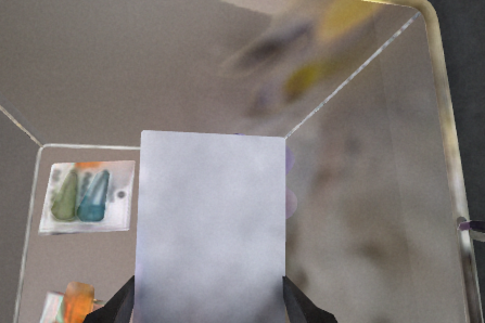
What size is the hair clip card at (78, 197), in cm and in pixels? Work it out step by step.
True span: about 7.0 cm
Endpoints: (44, 199), (132, 196)
Span in pixels = sqrt((132 - 44)^2 + (199 - 196)^2) = 88 px
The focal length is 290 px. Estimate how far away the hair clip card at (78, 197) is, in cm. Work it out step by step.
Depth = focal length * true span / span in pixels = 290 * 7.0 / 88 = 23.1 cm
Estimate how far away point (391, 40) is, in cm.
16.0
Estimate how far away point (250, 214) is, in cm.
14.6
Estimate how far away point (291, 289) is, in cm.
13.0
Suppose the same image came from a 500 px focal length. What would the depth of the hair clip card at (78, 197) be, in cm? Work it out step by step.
Depth = focal length * true span / span in pixels = 500 * 7.0 / 88 = 39.8 cm
